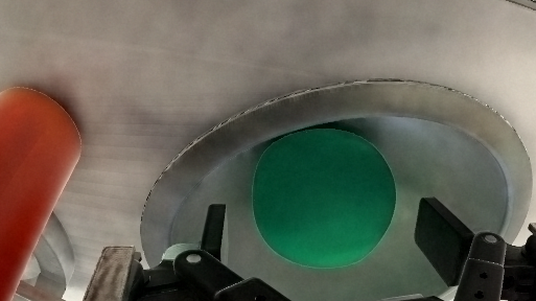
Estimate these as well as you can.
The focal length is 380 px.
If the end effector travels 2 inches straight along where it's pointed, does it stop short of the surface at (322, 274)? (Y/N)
N.
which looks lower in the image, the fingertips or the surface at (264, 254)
The surface at (264, 254).
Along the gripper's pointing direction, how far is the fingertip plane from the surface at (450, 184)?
0.3 inches.
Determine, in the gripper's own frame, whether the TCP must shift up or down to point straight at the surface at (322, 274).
Down.
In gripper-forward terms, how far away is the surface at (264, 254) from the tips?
1.3 inches.
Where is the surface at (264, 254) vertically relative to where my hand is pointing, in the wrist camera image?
Down by 1.7 inches.
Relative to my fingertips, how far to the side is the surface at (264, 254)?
Left by 0.9 inches.
